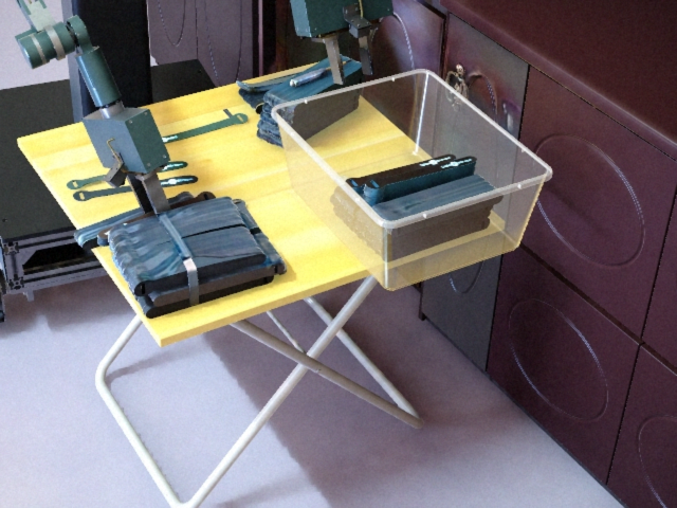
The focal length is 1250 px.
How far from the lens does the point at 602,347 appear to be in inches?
81.69

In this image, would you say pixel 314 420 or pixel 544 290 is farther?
pixel 314 420

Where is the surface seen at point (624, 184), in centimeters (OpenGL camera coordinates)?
(43.5, 10.5, -190.3)

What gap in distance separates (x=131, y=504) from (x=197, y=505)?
0.415ft

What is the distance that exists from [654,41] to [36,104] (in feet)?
4.459

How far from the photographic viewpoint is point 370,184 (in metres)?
1.880

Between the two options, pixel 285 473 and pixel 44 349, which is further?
pixel 44 349

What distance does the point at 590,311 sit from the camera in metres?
2.072

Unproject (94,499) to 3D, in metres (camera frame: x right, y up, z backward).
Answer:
(-0.422, -0.424, -2.167)

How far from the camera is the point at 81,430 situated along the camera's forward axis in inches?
90.46

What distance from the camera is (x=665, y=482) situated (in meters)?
2.041

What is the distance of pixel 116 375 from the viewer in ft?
7.934

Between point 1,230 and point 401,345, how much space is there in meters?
0.810

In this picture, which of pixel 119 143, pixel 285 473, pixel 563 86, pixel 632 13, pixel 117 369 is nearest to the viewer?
pixel 119 143

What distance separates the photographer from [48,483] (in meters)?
2.193

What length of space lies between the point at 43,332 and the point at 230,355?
0.380 meters

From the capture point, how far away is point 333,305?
2610mm
